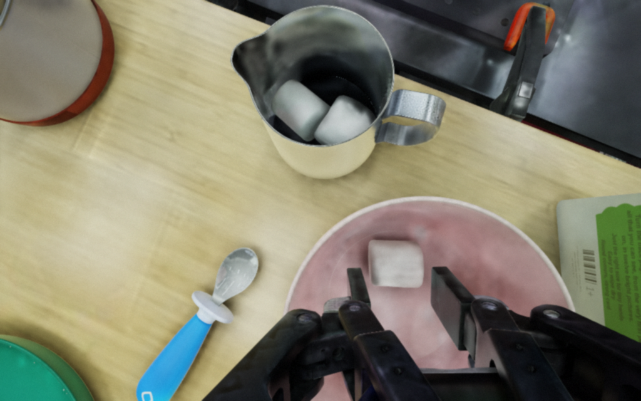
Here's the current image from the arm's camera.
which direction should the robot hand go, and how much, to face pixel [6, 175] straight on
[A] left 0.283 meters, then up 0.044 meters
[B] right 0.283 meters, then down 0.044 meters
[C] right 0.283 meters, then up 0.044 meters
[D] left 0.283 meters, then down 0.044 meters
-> [A] left 0.283 meters, then up 0.044 meters
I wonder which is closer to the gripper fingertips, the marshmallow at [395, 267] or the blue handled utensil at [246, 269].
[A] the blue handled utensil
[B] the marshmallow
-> [B] the marshmallow
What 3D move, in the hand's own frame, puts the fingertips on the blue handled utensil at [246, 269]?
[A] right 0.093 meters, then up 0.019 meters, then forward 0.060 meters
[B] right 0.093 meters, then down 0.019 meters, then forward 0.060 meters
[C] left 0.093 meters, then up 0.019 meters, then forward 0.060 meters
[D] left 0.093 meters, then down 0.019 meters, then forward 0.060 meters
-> [D] left 0.093 meters, then down 0.019 meters, then forward 0.060 meters
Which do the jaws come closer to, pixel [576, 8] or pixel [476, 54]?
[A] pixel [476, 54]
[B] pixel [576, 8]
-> [A] pixel [476, 54]
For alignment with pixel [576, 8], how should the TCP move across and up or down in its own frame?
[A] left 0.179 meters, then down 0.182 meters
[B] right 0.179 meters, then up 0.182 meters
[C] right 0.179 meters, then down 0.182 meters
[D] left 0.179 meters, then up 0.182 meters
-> [B] right 0.179 meters, then up 0.182 meters
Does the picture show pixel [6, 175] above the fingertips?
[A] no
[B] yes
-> [B] yes
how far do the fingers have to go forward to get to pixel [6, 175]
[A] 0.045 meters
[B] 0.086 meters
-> [B] 0.086 meters
